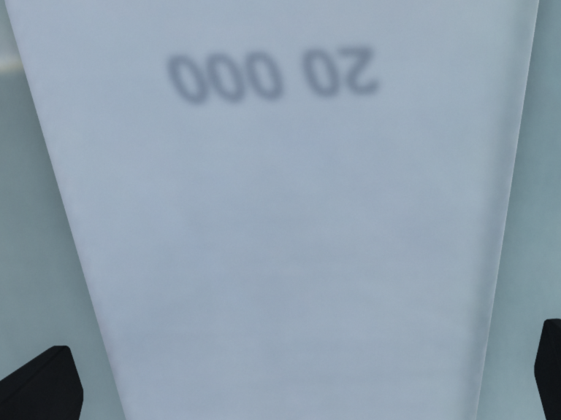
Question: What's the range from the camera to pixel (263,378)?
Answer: 10.7 centimetres

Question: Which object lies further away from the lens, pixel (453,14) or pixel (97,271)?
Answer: Pixel (97,271)

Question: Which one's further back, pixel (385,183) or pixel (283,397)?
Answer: Pixel (283,397)

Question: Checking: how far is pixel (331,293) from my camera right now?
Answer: 9.7 centimetres

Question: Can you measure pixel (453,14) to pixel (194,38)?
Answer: 3.3 centimetres

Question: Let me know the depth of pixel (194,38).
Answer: 7.6 centimetres

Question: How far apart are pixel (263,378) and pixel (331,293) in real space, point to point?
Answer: 2.3 centimetres

